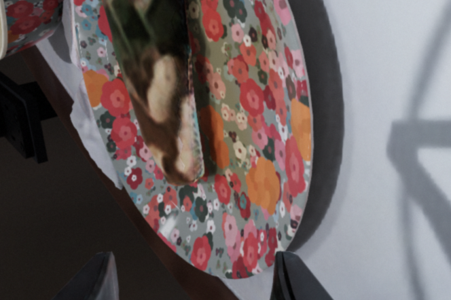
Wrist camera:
The scene depth at the floral plate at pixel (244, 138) is 24.4 cm.
In the gripper's forward direction, the gap from the tips to the spot at pixel (230, 250) measures 12.5 cm.
From the lens, the spot at pixel (164, 93) is about 24.8 cm away.
Relative to the end effector, the floral plate falls on the right.
